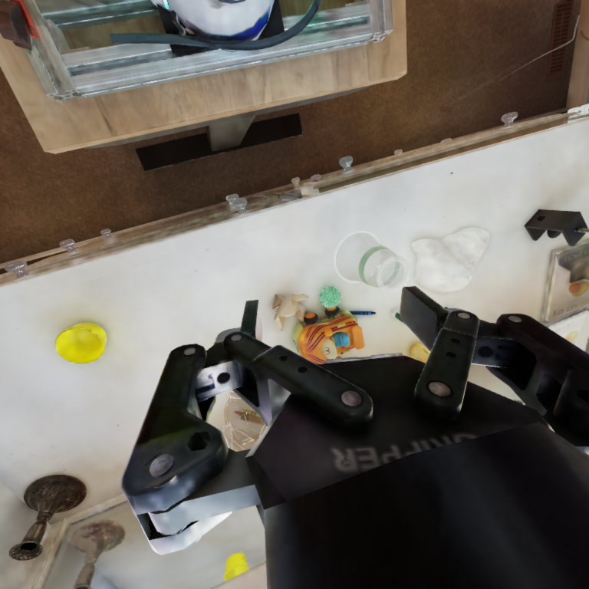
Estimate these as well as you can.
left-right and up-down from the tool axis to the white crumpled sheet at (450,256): right: 0.29 m / down: 0.07 m
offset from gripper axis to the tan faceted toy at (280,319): left: 0.03 m / down: 0.15 m
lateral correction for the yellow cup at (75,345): left: 0.34 m
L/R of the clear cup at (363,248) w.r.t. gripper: right
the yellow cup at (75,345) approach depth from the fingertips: 0.21 m
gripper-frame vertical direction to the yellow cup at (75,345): down
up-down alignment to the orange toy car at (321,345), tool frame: down: 0.20 m
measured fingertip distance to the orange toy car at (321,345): 0.30 m
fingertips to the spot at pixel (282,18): left: 0.01 m / up: 0.27 m / forward: 0.35 m
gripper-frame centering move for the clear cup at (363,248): right: 0.11 m / down: 0.04 m
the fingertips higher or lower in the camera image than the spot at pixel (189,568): higher
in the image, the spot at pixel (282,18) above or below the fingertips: above
